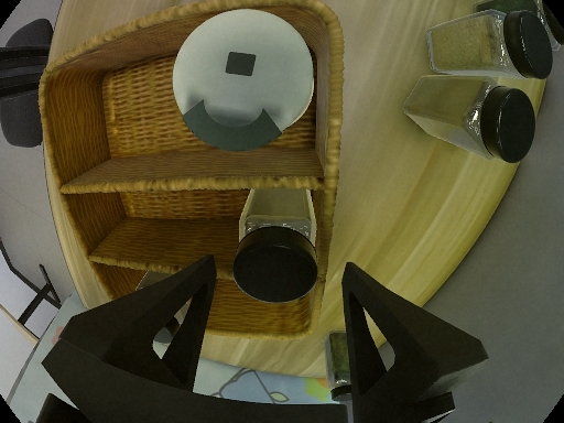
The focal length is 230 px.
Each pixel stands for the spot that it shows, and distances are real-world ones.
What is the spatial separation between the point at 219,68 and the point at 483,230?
0.34m

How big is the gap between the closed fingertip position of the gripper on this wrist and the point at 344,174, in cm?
12.1

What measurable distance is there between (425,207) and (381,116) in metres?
0.11

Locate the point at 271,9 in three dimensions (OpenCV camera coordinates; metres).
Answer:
(-0.005, -0.102, 0.085)

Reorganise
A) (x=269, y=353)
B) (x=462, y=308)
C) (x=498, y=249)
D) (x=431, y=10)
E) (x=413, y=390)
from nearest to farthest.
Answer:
(x=413, y=390), (x=431, y=10), (x=498, y=249), (x=462, y=308), (x=269, y=353)

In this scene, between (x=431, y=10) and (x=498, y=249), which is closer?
(x=431, y=10)

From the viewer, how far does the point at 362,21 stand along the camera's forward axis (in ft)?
0.44

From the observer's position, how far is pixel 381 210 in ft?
0.71

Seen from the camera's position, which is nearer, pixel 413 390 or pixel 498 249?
pixel 413 390

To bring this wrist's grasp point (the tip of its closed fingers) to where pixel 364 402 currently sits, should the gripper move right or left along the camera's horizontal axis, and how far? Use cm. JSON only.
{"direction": "right", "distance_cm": 3.3}

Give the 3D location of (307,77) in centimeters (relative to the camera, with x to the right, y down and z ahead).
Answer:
(0.8, -4.0, 6.1)

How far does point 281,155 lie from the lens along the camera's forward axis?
162 millimetres

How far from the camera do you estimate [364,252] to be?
240 millimetres

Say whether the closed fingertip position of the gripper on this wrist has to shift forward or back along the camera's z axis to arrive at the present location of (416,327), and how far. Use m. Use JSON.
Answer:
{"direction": "back", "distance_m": 0.063}

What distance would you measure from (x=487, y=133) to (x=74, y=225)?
0.964 feet

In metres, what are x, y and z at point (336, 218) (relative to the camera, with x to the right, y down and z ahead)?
(0.053, 0.007, 0.221)

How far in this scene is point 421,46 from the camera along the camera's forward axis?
0.454 ft

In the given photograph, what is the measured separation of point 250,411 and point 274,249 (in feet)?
0.24

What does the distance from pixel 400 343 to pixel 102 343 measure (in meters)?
0.07

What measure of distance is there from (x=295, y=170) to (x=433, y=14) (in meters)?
0.20

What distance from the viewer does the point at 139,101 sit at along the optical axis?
0.535 ft

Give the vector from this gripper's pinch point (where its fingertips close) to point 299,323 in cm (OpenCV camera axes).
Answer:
(1.7, 7.6, 8.6)

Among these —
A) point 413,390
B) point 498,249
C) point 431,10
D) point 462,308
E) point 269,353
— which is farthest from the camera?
point 269,353

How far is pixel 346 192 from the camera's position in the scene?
0.21 metres

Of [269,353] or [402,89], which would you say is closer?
[402,89]

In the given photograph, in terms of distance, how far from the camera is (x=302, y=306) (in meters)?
0.21

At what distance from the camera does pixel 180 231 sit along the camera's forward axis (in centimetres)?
19.7
